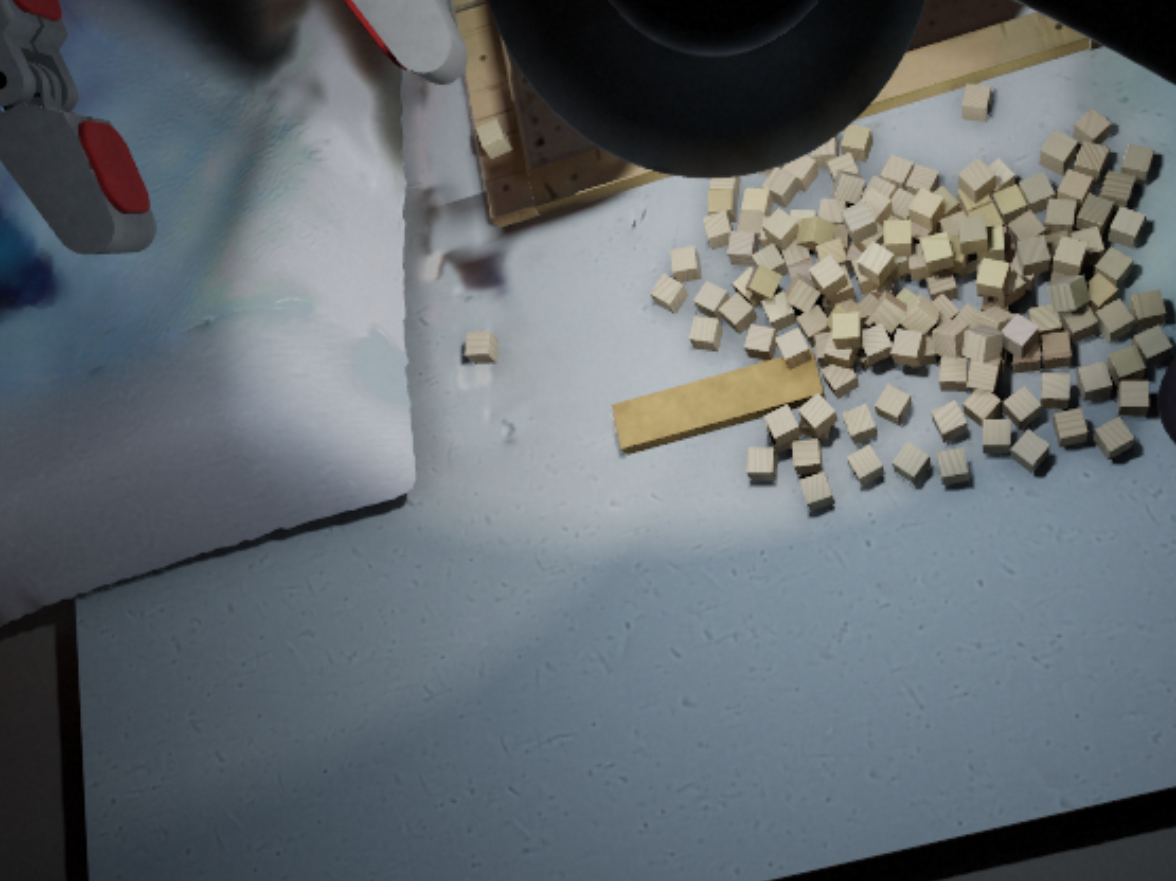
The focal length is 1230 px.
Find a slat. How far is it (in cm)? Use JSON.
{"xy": [672, 416], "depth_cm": 47.1}
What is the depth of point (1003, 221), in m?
0.470
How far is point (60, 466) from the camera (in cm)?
47.4
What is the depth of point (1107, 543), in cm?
43.6
